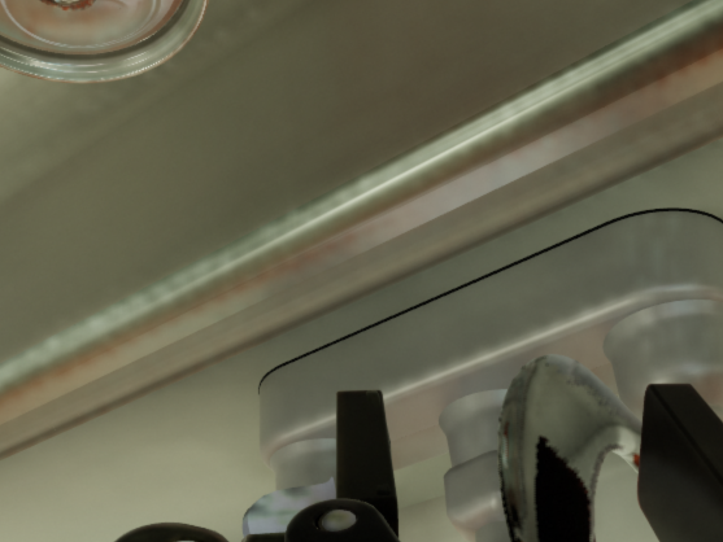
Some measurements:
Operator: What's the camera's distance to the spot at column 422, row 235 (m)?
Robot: ~0.240 metres
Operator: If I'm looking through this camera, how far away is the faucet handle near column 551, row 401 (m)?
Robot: ~0.155 metres
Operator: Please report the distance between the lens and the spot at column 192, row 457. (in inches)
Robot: ~13.4 inches
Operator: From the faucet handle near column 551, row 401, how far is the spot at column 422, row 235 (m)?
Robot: ~0.090 metres
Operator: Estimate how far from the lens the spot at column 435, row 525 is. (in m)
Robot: ~0.373 metres
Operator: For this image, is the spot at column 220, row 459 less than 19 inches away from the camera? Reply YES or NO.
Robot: YES
